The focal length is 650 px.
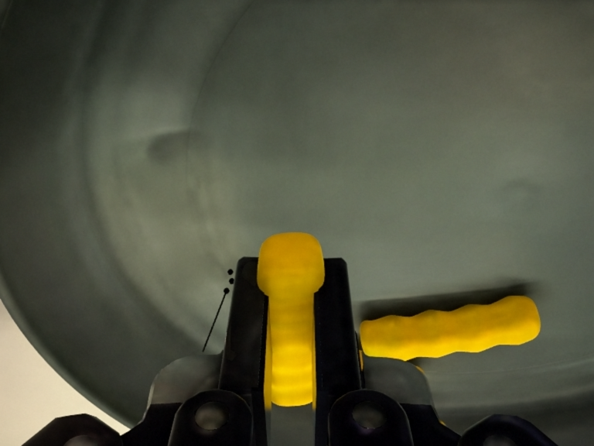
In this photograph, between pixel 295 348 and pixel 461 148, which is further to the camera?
pixel 461 148

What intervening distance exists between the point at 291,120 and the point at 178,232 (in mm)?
48

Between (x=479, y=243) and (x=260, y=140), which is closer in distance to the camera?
(x=260, y=140)

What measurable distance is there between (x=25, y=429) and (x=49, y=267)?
0.147 metres

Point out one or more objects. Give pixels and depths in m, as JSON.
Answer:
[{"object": "yellow fry", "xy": [513, 325], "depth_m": 0.189}]

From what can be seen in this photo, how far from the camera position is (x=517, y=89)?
0.146 meters

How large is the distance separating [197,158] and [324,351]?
6.8cm

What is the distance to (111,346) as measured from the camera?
184mm

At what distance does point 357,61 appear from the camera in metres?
0.140

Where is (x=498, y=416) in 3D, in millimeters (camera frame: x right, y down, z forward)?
(30, 29, 97)

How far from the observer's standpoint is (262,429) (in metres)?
0.110

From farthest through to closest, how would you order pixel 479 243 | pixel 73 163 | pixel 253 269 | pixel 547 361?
pixel 547 361, pixel 479 243, pixel 73 163, pixel 253 269

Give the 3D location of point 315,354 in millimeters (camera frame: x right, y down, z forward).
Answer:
(3, 22, 112)

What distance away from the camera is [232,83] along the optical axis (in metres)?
0.144

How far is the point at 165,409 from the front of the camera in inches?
4.13

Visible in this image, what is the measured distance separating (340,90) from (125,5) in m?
0.048

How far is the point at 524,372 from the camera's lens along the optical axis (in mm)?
231

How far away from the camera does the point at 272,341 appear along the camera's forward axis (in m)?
0.136
